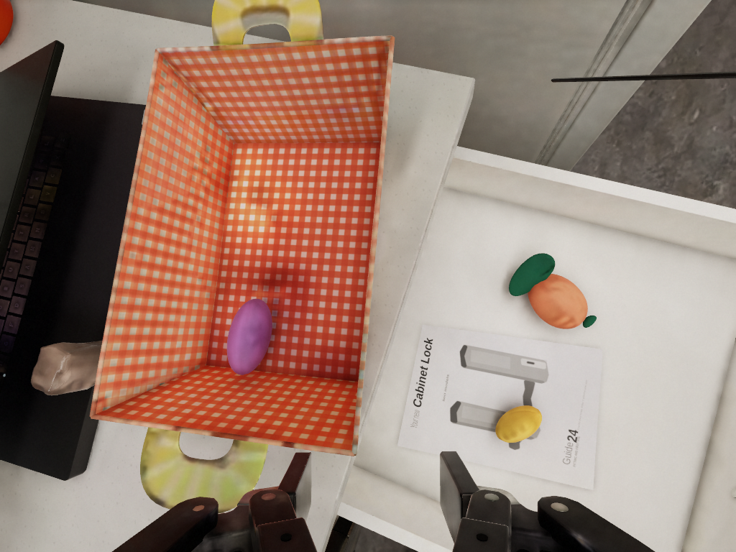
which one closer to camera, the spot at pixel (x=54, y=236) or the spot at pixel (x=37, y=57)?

Weighing the spot at pixel (x=54, y=236) against the spot at pixel (x=37, y=57) for camera distance, the nearer is the spot at pixel (x=37, y=57).

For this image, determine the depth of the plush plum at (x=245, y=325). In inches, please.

Looking through the camera, the plush plum at (x=245, y=325) is about 11.7 in away.

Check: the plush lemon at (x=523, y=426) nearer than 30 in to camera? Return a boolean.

true

